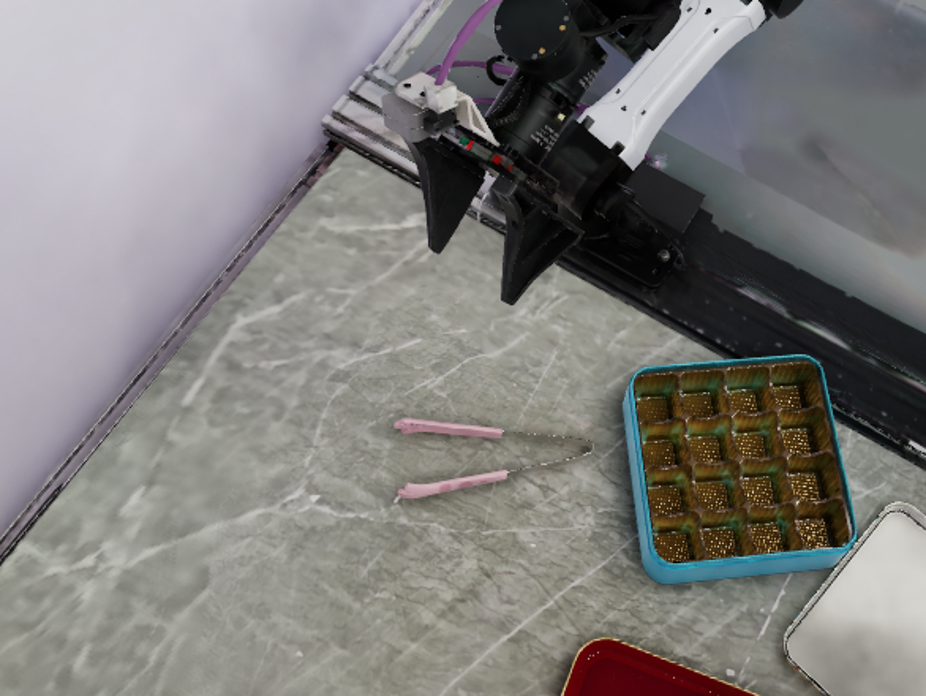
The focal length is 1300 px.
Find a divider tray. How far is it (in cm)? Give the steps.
Position in the image: (716, 453)
Opposite edges: (643, 470), (835, 449)
Apparent size = sqrt((835 - 643)^2 + (470 - 449)^2) = 193 px
Physical size ≈ 17.6 cm
Distance from the camera = focal length * physical size / apparent size = 1300 * 17.6 / 193 = 118.5 cm
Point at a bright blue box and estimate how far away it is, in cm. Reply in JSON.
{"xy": [669, 571], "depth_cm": 111.6}
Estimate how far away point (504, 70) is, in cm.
134.6
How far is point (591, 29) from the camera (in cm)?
97.4
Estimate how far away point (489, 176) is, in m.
1.356
